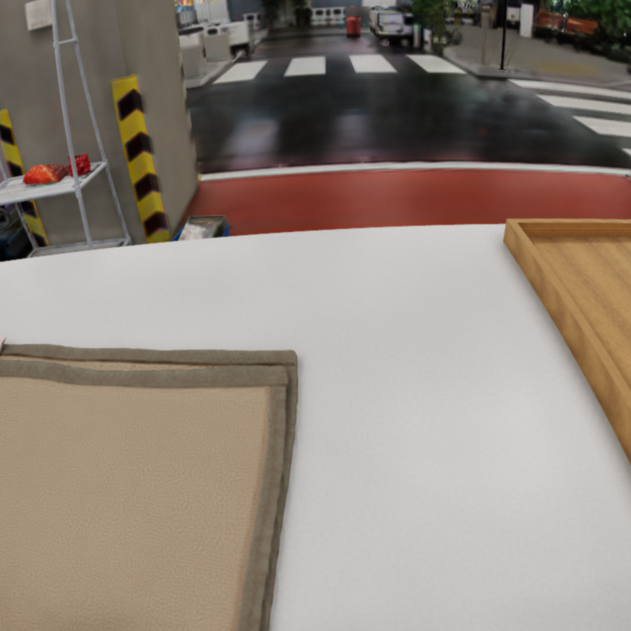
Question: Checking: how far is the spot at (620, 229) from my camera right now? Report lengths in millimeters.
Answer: about 433 millimeters

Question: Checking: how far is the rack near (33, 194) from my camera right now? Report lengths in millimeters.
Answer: about 1640 millimeters

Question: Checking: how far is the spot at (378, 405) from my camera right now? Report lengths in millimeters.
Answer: about 301 millimeters

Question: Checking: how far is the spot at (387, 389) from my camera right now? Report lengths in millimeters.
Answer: about 311 millimeters

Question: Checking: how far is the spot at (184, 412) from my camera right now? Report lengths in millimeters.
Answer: about 296 millimeters

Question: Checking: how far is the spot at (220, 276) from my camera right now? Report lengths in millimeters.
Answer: about 432 millimeters

